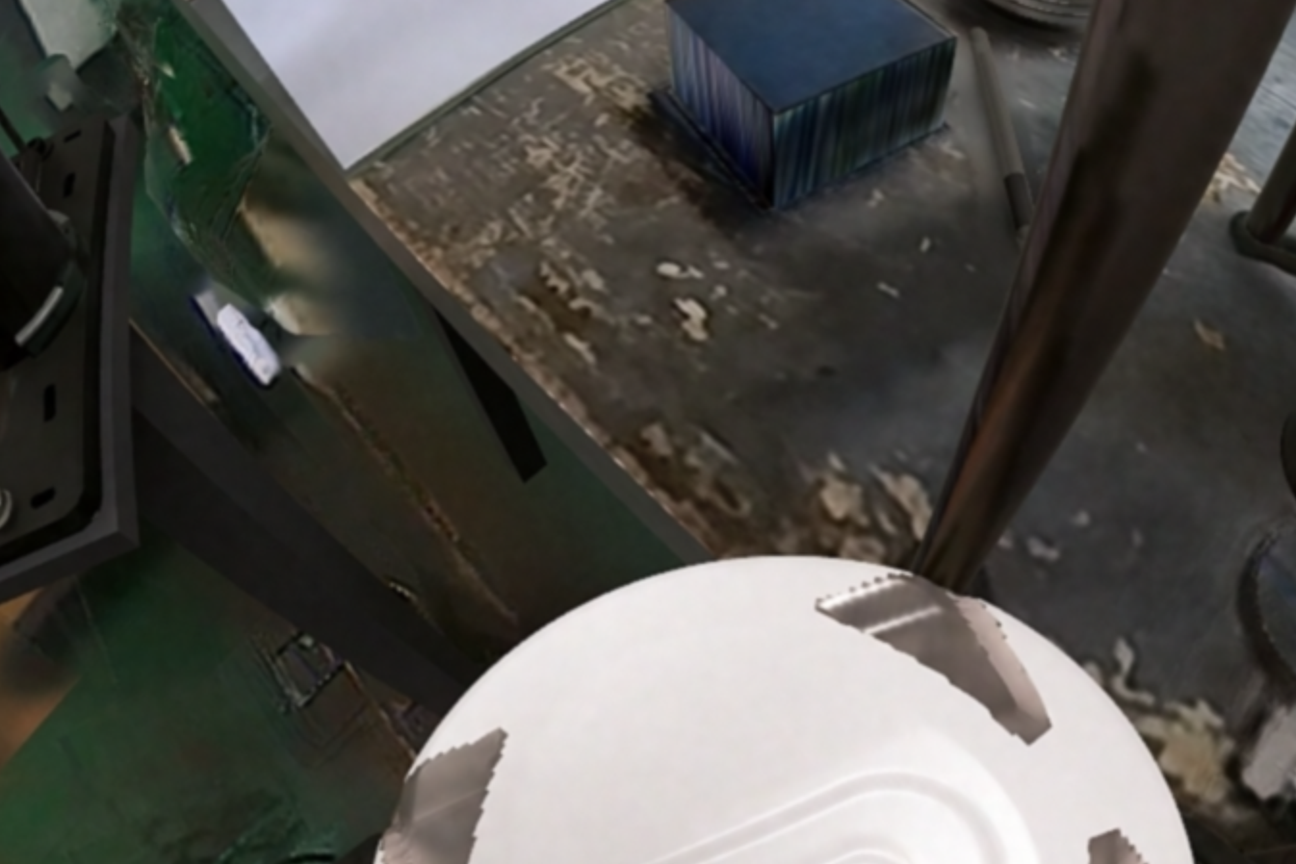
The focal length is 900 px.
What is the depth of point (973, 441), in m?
0.151
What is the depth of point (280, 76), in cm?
33.9
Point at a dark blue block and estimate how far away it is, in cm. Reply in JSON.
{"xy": [759, 47], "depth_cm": 27.5}
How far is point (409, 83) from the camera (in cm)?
33.0
